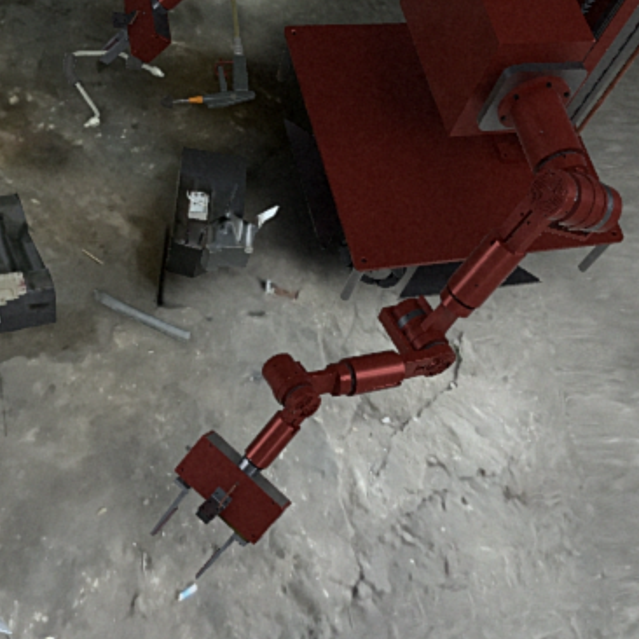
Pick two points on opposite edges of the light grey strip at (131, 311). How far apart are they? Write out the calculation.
True span ≈ 20.0 cm
Endpoints: (92, 293), (188, 338)
Span in the image = √((188 - 92)² + (338 - 293)²) = 106 px
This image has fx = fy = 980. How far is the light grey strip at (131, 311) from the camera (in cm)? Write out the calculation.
Distance = focal length · true span / span in the image = 980 · 20.0 / 106 = 184.9 cm
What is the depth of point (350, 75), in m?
1.93
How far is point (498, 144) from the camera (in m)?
1.92
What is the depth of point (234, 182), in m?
1.92
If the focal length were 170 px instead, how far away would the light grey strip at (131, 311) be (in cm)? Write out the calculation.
Distance = focal length · true span / span in the image = 170 · 20.0 / 106 = 32.1 cm
